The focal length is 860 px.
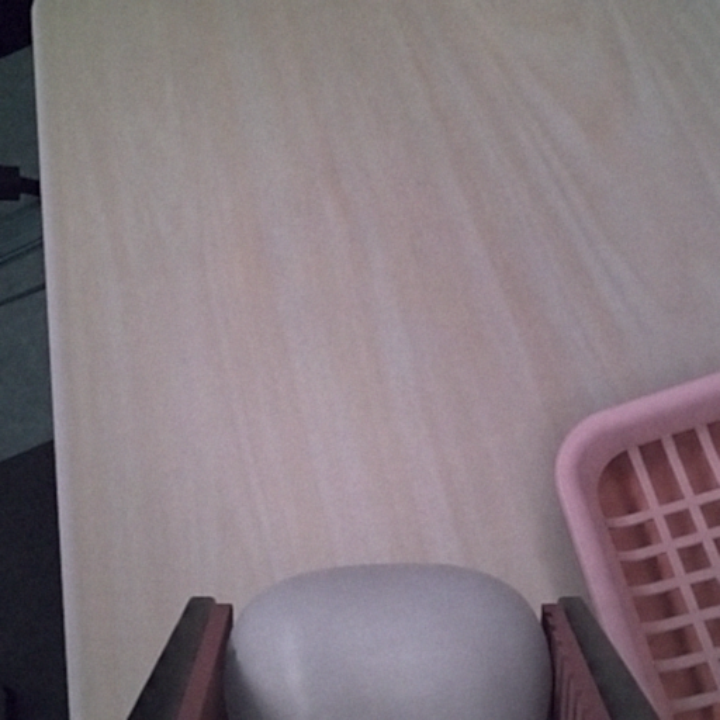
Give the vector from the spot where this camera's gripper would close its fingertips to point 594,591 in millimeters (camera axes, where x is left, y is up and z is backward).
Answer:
(-54, -9, -68)

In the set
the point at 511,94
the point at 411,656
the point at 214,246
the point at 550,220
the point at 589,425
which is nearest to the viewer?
the point at 411,656

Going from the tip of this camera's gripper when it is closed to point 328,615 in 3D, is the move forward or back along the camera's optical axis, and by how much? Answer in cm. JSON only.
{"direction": "back", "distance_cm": 2.1}

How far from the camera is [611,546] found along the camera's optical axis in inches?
8.89

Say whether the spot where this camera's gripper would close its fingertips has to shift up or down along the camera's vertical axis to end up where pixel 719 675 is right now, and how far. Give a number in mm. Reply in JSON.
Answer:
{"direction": "down", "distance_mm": 28}

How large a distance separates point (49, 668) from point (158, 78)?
463mm

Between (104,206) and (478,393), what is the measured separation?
20.6cm

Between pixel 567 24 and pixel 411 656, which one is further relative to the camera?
pixel 567 24

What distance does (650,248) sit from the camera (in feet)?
0.928

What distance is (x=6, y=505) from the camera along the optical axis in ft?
2.428

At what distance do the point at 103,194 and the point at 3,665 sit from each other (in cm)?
44.9

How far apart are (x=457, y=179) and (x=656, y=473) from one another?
0.134m

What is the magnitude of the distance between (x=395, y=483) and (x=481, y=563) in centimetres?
3.9

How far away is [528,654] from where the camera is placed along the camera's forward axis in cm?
12.7

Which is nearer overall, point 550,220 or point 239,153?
point 550,220

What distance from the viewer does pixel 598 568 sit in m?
0.216

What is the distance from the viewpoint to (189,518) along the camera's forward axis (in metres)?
0.306

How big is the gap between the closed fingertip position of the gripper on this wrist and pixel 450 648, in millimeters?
27

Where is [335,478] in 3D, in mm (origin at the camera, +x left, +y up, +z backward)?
(8, -40, -291)

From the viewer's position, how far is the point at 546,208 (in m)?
0.304

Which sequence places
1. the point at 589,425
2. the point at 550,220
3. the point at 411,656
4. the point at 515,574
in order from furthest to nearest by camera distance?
the point at 550,220
the point at 515,574
the point at 589,425
the point at 411,656

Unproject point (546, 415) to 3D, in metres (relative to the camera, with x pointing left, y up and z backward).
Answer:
(-0.059, -0.018, -0.272)

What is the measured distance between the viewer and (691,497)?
9.03 inches

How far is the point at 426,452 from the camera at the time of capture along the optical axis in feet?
0.927

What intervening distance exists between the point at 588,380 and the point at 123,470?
0.571ft

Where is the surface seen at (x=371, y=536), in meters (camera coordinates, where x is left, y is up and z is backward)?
(-0.004, -0.057, -0.278)

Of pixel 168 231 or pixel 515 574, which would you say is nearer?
pixel 515 574
